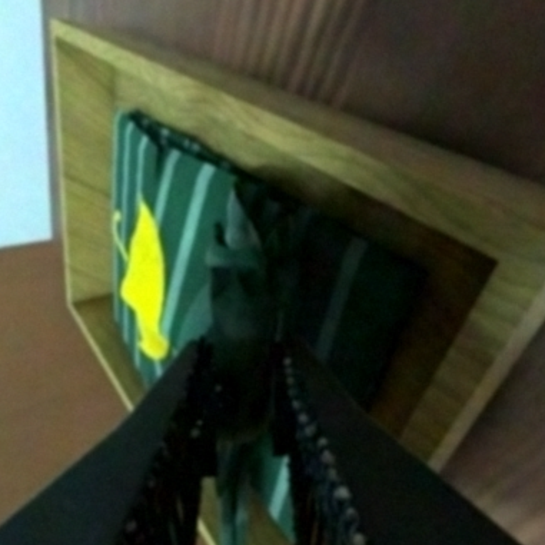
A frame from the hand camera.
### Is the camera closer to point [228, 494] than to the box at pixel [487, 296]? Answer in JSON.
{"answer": false}

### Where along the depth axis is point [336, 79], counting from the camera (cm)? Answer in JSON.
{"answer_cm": 13.5}

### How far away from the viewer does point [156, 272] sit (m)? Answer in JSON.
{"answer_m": 0.192}

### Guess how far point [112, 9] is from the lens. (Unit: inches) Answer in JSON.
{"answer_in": 9.6}

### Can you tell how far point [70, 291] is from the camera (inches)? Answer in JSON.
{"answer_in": 12.5}

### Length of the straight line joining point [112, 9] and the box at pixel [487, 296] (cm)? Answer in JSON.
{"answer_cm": 28.1}

